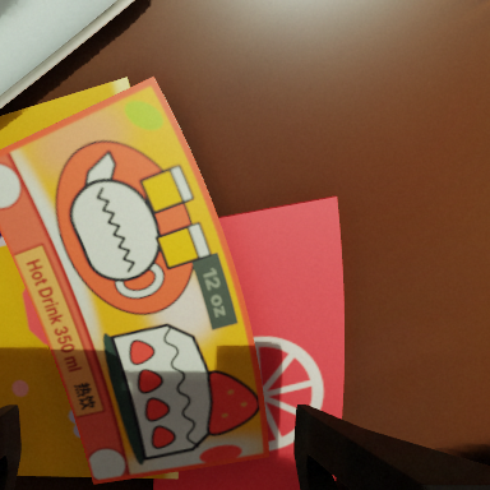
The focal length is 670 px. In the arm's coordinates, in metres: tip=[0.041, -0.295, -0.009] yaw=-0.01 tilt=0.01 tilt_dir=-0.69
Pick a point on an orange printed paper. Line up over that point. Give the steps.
Orange printed paper: at (142, 208)
Going straight down, the gripper lands at: (157, 379)
Gap right in the picture ≈ -0.004 m
Gap up in the picture ≈ 0.051 m
Picture right, in the arm's axes = (cos(yaw), sin(yaw)) = (cos(-0.01), sin(-0.01)) = (1.000, -0.010)
Picture up, in the arm's axes = (-sin(yaw), cos(yaw)) = (0.010, 1.000)
Move = gap right × picture right + gap up × picture up = -0.004 × (1.000, -0.010) + 0.051 × (0.010, 1.000) = (-0.003, 0.051) m
Goal = tip + move = (0.041, -0.295) + (-0.003, 0.051) = (0.038, -0.244) m
Length of the move = √((-0.003)² + 0.051²) = 0.051 m
Lined up to begin with (within 0.02 m)? 0.051 ≥ 0.02, so no
